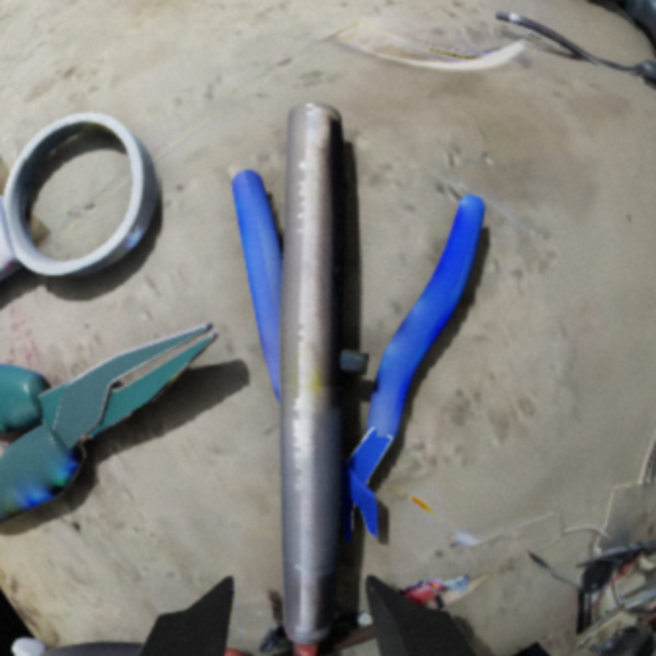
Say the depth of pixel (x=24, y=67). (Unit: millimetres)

Depth: 112 millimetres.

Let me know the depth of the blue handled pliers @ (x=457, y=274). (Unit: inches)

Estimated at 4.5 inches.

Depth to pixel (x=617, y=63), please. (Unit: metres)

I'd say 0.143 metres.

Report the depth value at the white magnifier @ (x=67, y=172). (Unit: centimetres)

That's 10.7 centimetres.

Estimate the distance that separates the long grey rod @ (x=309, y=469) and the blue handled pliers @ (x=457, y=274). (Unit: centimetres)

~7.2 centimetres

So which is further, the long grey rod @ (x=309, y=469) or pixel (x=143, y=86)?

Pixel (x=143, y=86), it's more distant.

